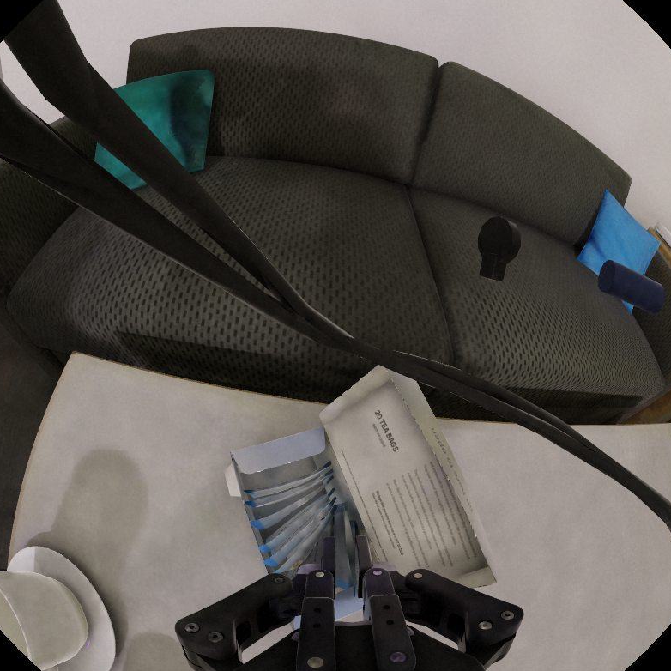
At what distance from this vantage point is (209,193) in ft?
1.589

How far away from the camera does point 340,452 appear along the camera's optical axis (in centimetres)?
19.2

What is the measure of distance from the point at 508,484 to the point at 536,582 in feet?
0.423

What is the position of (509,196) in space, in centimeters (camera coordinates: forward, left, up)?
(66.3, -46.1, 37.0)

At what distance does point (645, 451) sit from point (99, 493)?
799mm

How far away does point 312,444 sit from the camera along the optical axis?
0.634 ft

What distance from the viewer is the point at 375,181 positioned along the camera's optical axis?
0.643m

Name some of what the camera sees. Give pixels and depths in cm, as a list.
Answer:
- tea sachet (296,523): 16.4 cm

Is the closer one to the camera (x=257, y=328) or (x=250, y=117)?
(x=257, y=328)

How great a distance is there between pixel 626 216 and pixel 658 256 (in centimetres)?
17.7

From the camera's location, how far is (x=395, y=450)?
170 mm

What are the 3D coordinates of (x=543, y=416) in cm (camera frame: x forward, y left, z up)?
(7.9, -6.6, -2.6)

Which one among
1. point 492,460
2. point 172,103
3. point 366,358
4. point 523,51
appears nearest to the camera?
point 366,358

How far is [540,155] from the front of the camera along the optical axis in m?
0.578

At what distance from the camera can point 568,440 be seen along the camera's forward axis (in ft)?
0.233

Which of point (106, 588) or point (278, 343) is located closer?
point (106, 588)

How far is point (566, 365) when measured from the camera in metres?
0.419

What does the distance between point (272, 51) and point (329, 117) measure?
0.684 feet
